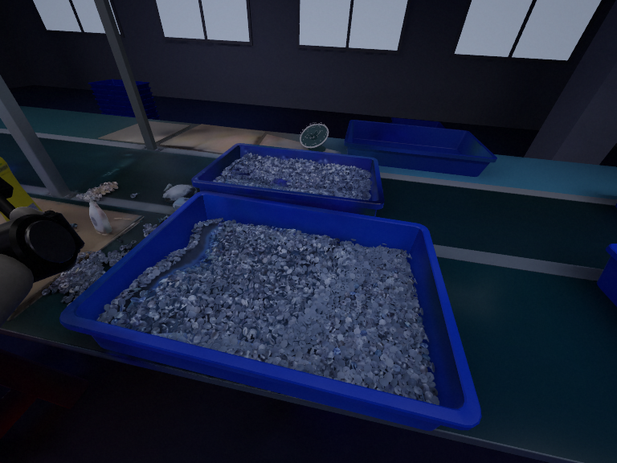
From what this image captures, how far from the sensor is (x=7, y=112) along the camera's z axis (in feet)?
2.17

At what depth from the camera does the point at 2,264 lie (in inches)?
8.38

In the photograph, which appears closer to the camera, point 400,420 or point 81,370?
point 400,420

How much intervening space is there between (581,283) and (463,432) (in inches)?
21.25

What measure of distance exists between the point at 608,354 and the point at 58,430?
166.6 centimetres

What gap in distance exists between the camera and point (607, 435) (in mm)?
377

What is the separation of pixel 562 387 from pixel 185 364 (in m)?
0.64

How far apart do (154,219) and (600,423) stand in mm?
1041

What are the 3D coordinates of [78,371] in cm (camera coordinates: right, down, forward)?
(-101.4, 61.8, 110.3)

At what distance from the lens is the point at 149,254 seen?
1.742 ft

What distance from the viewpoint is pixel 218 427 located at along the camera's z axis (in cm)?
97.0

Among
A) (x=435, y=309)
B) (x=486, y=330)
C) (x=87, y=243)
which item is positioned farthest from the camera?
(x=87, y=243)

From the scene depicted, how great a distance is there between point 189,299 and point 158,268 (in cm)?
11.0

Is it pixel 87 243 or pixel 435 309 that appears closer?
pixel 435 309

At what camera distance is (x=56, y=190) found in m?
0.80

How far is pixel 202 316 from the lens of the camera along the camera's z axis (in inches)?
18.26

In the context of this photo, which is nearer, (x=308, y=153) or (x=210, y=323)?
(x=210, y=323)

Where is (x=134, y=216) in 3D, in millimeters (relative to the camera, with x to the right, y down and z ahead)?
(-523, -45, 753)

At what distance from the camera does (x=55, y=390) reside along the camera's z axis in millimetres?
942

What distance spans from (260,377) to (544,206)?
113.2 cm

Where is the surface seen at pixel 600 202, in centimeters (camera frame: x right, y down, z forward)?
(111.5, -10.9, 95.5)

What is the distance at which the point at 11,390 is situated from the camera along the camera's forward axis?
82.6 cm

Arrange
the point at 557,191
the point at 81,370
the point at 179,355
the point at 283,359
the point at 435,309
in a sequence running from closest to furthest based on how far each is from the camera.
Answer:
the point at 179,355
the point at 283,359
the point at 435,309
the point at 557,191
the point at 81,370
